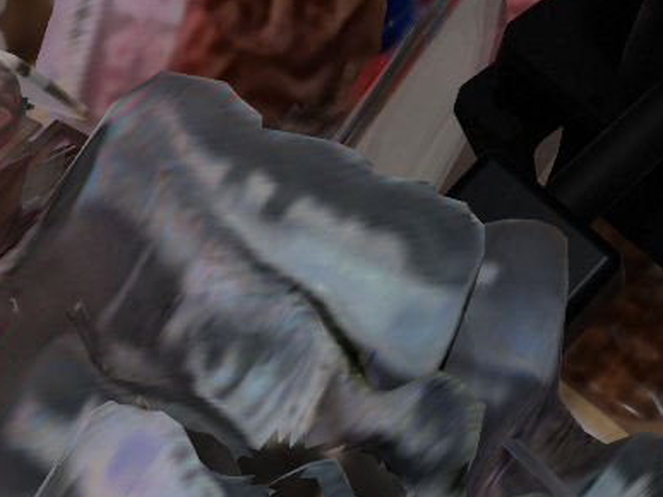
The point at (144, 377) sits 38.0 cm from the camera.
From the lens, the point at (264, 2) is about 61.3 cm away.
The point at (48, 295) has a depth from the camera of 38.6 cm.
